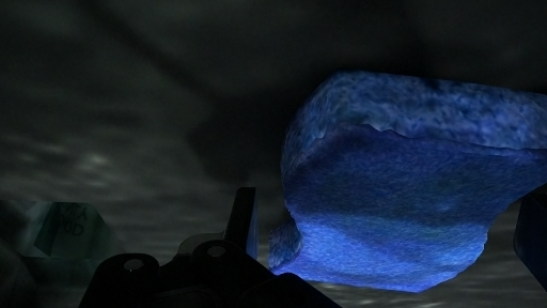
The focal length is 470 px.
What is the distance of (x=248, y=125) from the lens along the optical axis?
13.9cm

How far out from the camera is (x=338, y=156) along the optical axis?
116 mm

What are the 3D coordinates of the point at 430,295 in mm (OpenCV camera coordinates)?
(92, 83, 279)

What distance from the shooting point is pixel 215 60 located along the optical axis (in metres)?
0.12

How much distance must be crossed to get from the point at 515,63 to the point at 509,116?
0.041ft

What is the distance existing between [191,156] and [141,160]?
0.058 feet

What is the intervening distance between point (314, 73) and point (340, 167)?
0.03 m

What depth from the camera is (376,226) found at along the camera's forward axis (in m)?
0.14

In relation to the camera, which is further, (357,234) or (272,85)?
(357,234)

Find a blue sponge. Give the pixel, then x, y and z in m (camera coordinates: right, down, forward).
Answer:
(448, 148), at (0.040, -0.001, 0.109)

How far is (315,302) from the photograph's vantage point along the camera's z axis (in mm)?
88

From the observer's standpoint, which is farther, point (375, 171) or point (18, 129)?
point (18, 129)

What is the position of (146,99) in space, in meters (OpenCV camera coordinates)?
(-0.035, -0.015, 0.130)

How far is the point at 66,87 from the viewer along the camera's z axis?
12.7cm

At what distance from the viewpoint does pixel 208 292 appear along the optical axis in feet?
0.36

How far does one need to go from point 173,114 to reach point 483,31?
83 millimetres

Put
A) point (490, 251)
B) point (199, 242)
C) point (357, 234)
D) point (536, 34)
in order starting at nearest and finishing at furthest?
point (536, 34) → point (199, 242) → point (357, 234) → point (490, 251)

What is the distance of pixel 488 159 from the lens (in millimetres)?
112
